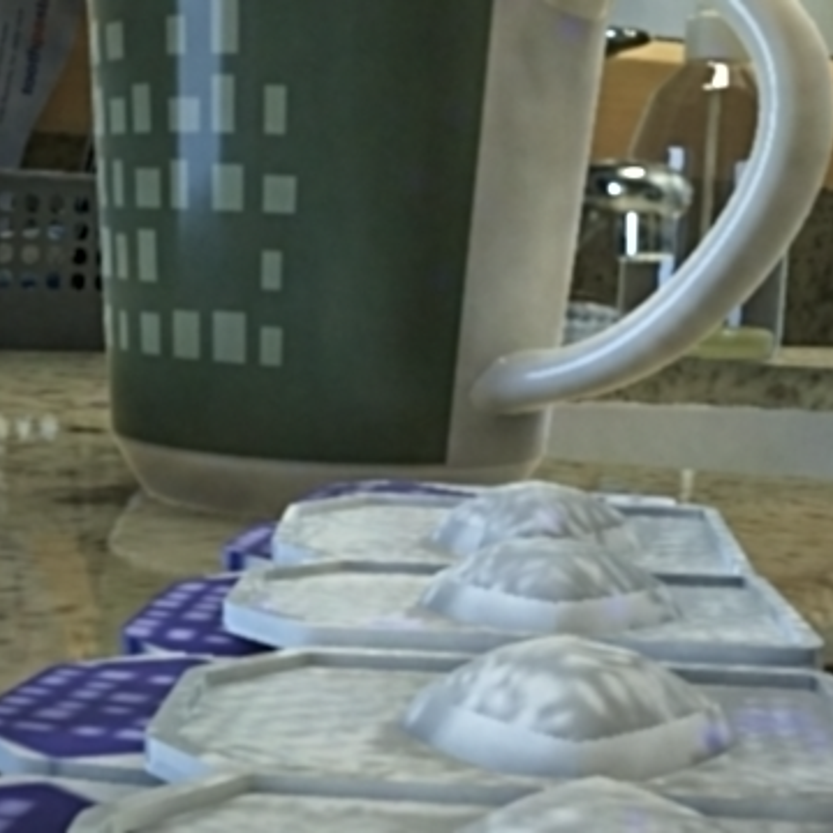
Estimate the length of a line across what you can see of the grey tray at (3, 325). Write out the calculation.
Physical span ≈ 6.1 cm
Edges: (20, 351), (24, 169)
Span in the image = sqrt((24 - 20)^2 + (351 - 169)^2) = 182 px
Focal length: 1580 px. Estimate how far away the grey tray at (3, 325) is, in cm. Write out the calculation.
Depth = focal length * physical span / span in the image = 1580 * 6.1 / 182 = 53.0 cm
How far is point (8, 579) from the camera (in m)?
0.190
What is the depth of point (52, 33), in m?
0.625
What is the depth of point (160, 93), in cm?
23.1
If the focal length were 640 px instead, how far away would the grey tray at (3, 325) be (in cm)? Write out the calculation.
Depth = focal length * physical span / span in the image = 640 * 6.1 / 182 = 21.5 cm
